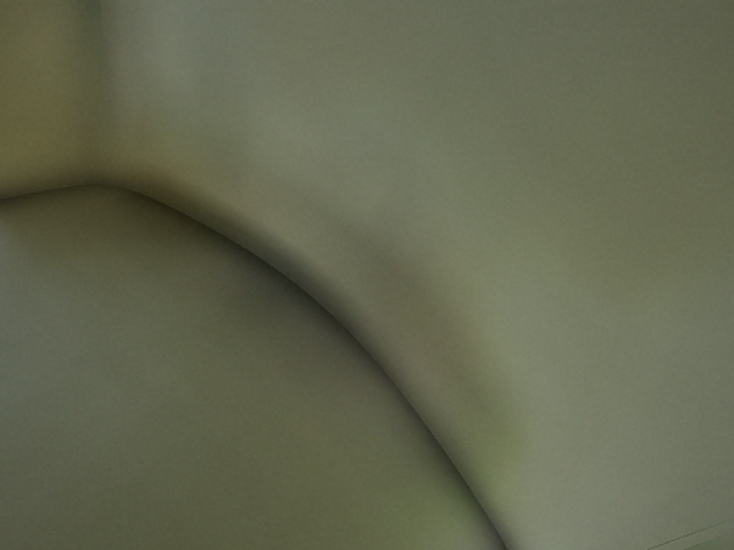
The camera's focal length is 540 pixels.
**What depth would a depth sensor at the camera report for the spot at (556, 40)?**
11.1 cm

**Could you estimate how far the spot at (424, 302) is from the camera?**
15.6 cm

**Would you say the spot at (22, 518) or the spot at (406, 206) is farther from the camera?**
the spot at (406, 206)

**Say the depth of the spot at (46, 209).**
18.1 cm

